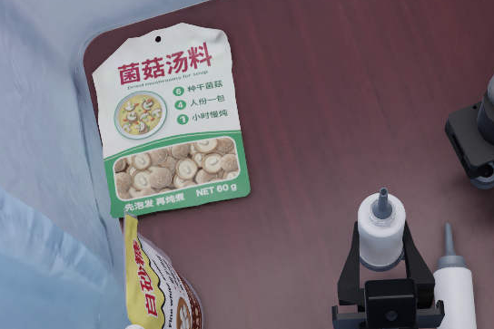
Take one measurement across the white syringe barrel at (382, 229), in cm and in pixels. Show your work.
Actual size ≈ 4.2 cm
Endpoints: (358, 229), (404, 229)
Size in the image = 404 - 358 = 46 px
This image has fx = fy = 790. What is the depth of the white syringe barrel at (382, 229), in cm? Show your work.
Distance from the camera = focal length * actual size / size in the image = 790 * 4.2 / 46 = 72.1 cm
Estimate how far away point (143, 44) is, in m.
1.061
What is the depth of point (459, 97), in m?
1.002
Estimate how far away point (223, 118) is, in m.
1.017
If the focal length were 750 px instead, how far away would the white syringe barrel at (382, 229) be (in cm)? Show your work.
Distance from the camera = focal length * actual size / size in the image = 750 * 4.2 / 46 = 68.5 cm
